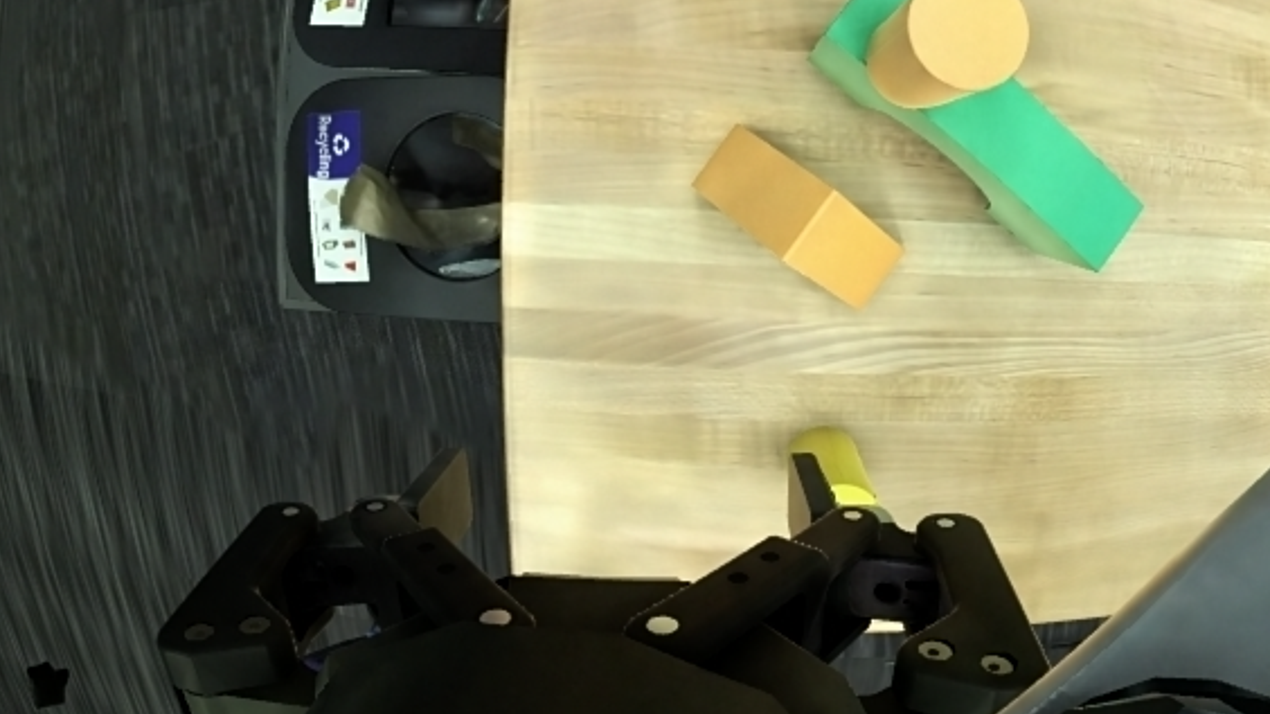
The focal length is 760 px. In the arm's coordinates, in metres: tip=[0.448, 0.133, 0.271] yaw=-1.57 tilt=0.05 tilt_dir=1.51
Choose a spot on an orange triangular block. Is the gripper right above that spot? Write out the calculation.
Orange triangular block: pixel (823, 244)
Going straight down, the gripper lands at: (675, 335)
Error right in the picture ≈ 0.067 m
Error up in the picture ≈ 0.050 m
Picture right, in the arm's axes = (cos(yaw), sin(yaw)) = (cos(-1.57), sin(-1.57)) = (0.001, -1.000)
Picture up, in the arm's axes = (-sin(yaw), cos(yaw)) = (1.000, 0.001)
Move = error right · picture right + error up · picture up = 0.067 · (0.001, -1.000) + 0.050 · (1.000, 0.001) = (0.050, -0.067) m
Target = tip + move = (0.448, 0.133) + (0.050, -0.067) = (0.498, 0.066) m
Length of the move = √(0.050² + (-0.067)²) = 0.084 m
Lined up (within 0.02 m)? 0.084 ≥ 0.02, so no
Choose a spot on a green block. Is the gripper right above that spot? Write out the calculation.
Green block: pixel (1063, 197)
Going straight down, the gripper lands at: (675, 335)
Error right in the picture ≈ 0.164 m
Error up in the picture ≈ 0.074 m
Picture right, in the arm's axes = (cos(yaw), sin(yaw)) = (cos(-1.57), sin(-1.57)) = (0.001, -1.000)
Picture up, in the arm's axes = (-sin(yaw), cos(yaw)) = (1.000, 0.001)
Move = error right · picture right + error up · picture up = 0.164 · (0.001, -1.000) + 0.074 · (1.000, 0.001) = (0.074, -0.164) m
Target = tip + move = (0.448, 0.133) + (0.074, -0.164) = (0.522, -0.031) m
Length of the move = √(0.074² + (-0.164)²) = 0.180 m
Lined up (within 0.02 m)? 0.180 ≥ 0.02, so no
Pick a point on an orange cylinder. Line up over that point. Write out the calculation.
Orange cylinder: pixel (944, 32)
Going straight down, the gripper lands at: (675, 335)
Error right in the picture ≈ 0.089 m
Error up in the picture ≈ 0.124 m
Picture right, in the arm's axes = (cos(yaw), sin(yaw)) = (cos(-1.57), sin(-1.57)) = (0.001, -1.000)
Picture up, in the arm's axes = (-sin(yaw), cos(yaw)) = (1.000, 0.001)
Move = error right · picture right + error up · picture up = 0.089 · (0.001, -1.000) + 0.124 · (1.000, 0.001) = (0.124, -0.089) m
Target = tip + move = (0.448, 0.133) + (0.124, -0.089) = (0.572, 0.044) m
Length of the move = √(0.124² + (-0.089)²) = 0.153 m
Lined up before moving (within 0.02 m)? 0.153 ≥ 0.02, so no
